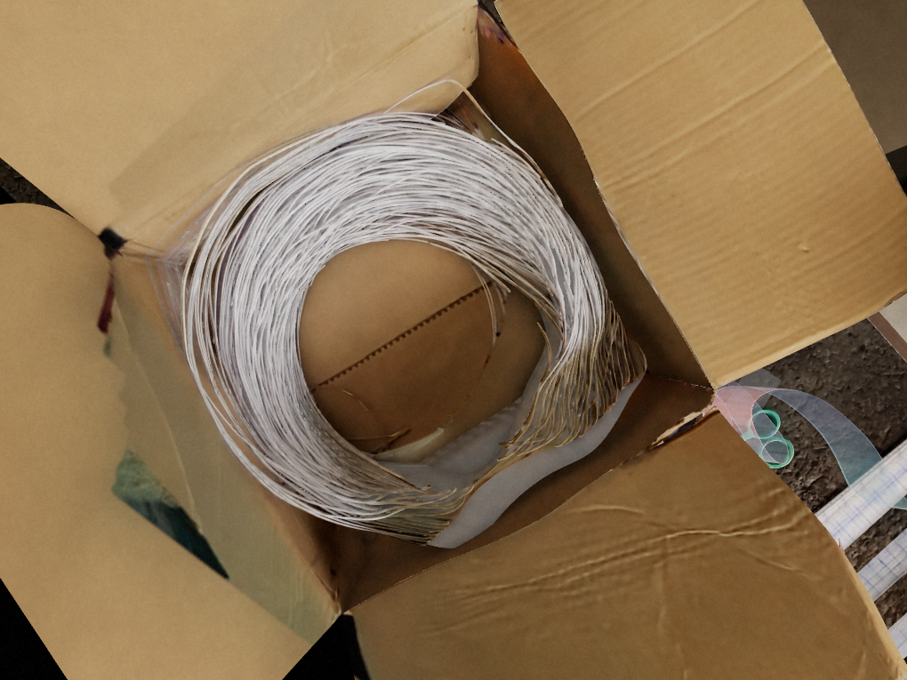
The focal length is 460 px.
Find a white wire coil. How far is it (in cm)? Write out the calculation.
Position in the image: (293, 239)
Edge pixels: (287, 144), (505, 508)
Size in the image = √((505 − 287)² + (508 − 144)²) = 424 px
Real size ≈ 30.7 cm
Distance from the camera = focal length × real size / size in the image = 460 × 30.7 / 424 = 33.3 cm
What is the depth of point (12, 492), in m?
0.239
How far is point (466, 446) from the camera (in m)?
0.385
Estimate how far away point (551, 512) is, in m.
0.291
